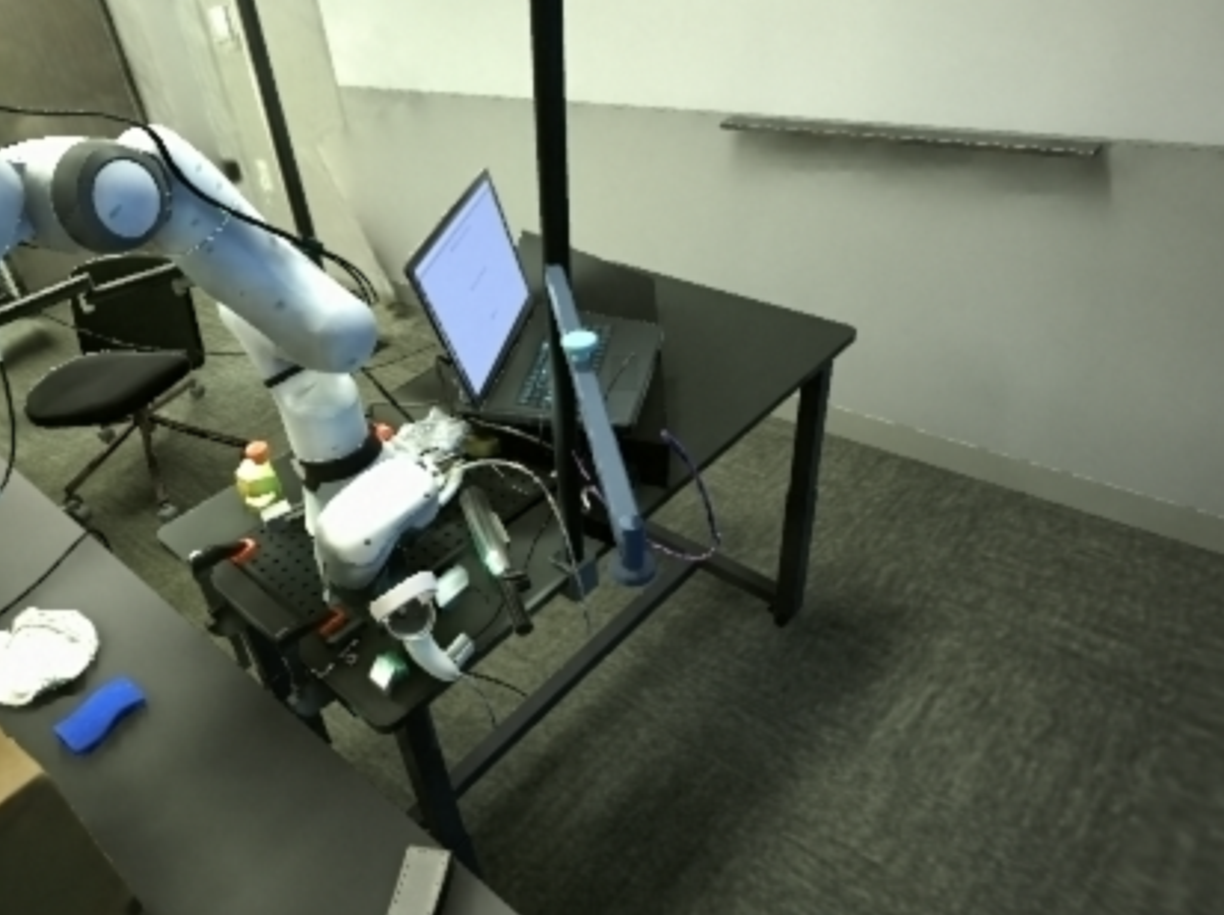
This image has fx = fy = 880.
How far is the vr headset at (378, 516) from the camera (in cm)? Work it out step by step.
Real size ~ 18.9 cm
Opposite edges: (323, 582), (420, 468)
Size in pixels = sqrt((420 - 323)**2 + (582 - 468)**2) = 150 px
Distance = focal length * real size / size in pixels = 880 * 18.9 / 150 = 110.9 cm
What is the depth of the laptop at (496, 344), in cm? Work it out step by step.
Real size ~ 36.2 cm
Opposite edges: (443, 216), (530, 426)
Size in pixels = sqrt((530 - 443)**2 + (426 - 216)**2) = 227 px
Distance = focal length * real size / size in pixels = 880 * 36.2 / 227 = 140.3 cm
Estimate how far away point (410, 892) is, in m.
0.923
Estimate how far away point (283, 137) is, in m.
1.323
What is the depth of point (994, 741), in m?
1.803
